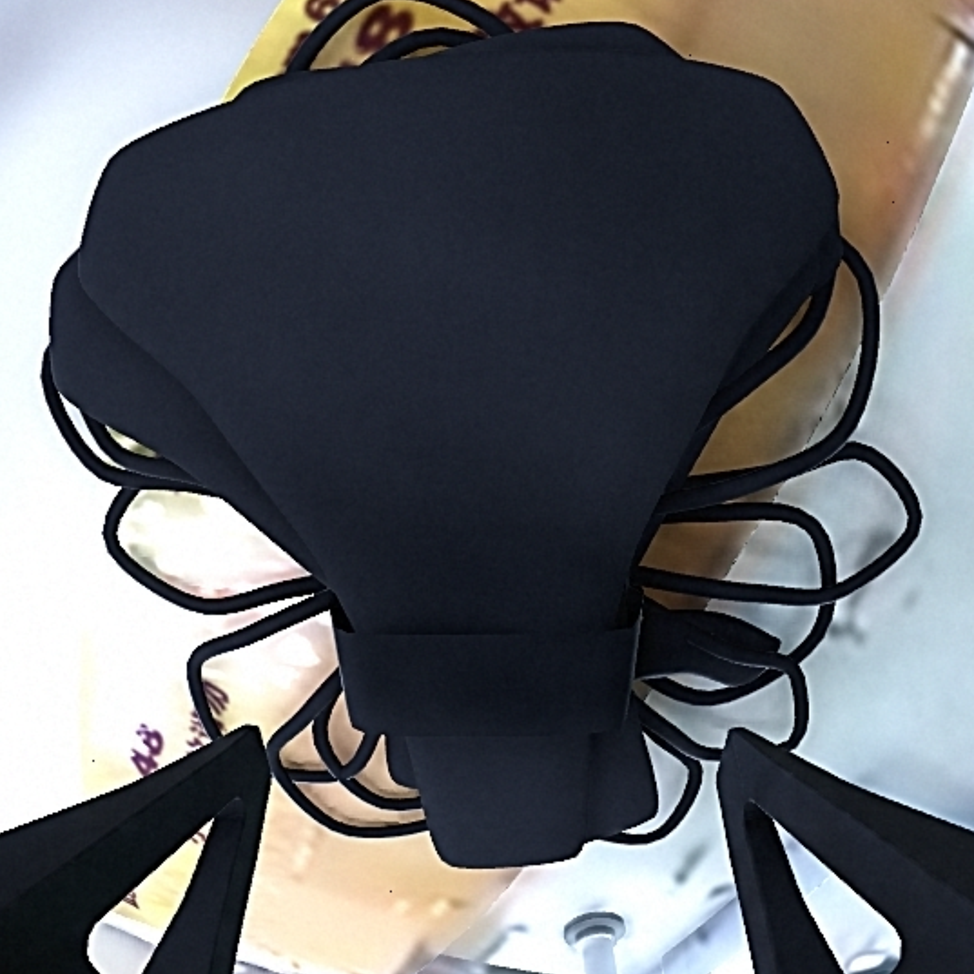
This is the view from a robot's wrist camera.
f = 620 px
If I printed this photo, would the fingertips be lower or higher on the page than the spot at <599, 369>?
In the photo, the fingertips appear lower than the spot at <599, 369>.
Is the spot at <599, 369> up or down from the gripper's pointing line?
To aim directly at the spot at <599, 369>, the end effector must shift, in its own frame, up.
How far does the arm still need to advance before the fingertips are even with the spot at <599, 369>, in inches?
For the fingertips to be even with the spot at <599, 369>, the arm must advance 1.3 in.
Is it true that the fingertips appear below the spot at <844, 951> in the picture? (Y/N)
N.
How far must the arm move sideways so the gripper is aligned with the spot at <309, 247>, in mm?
Taken left-right from the claw, the spot at <309, 247> is located 35 mm left.
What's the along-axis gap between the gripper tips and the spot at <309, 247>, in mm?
The remaining forward travel before the fingers are even with the spot at <309, 247> is 33 mm.
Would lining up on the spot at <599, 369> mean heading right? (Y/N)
Y
